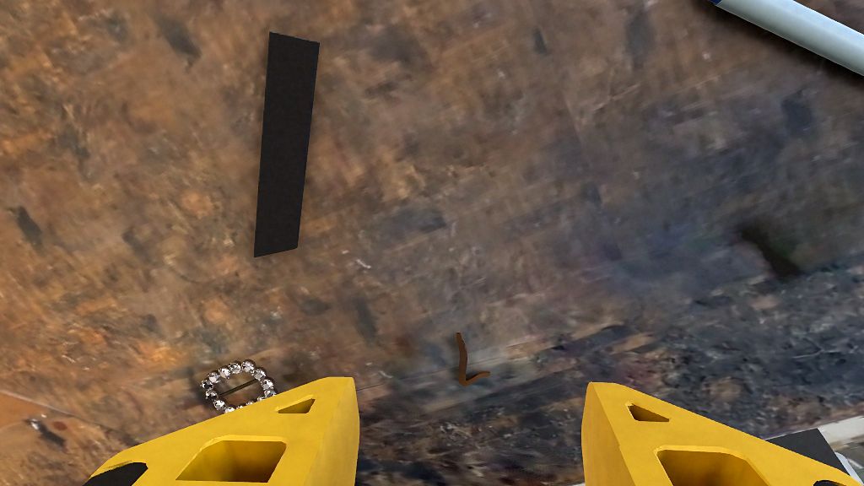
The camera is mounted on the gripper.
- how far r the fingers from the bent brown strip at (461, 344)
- 0.129 metres
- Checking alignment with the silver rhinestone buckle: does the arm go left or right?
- left
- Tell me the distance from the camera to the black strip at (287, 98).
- 0.191 metres
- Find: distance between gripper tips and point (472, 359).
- 0.136 metres
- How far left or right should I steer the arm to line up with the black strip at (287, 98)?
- left by 0.061 metres
